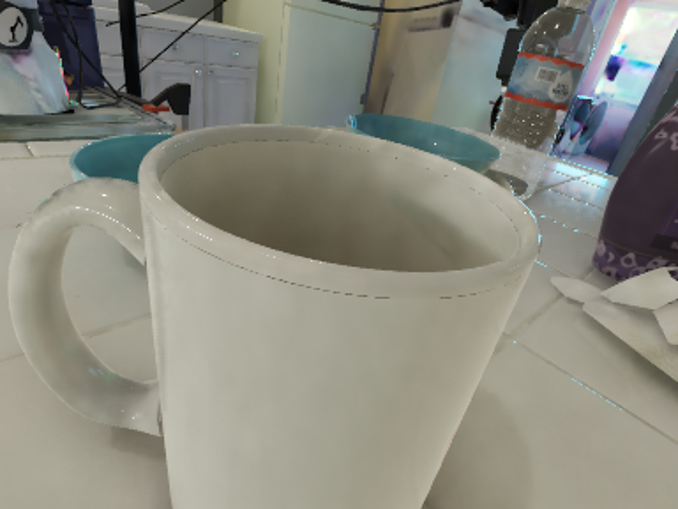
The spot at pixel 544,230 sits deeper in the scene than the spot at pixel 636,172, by 0.101 meters.
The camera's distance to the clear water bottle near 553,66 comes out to 0.349 meters.
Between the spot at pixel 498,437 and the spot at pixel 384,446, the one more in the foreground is the spot at pixel 384,446.
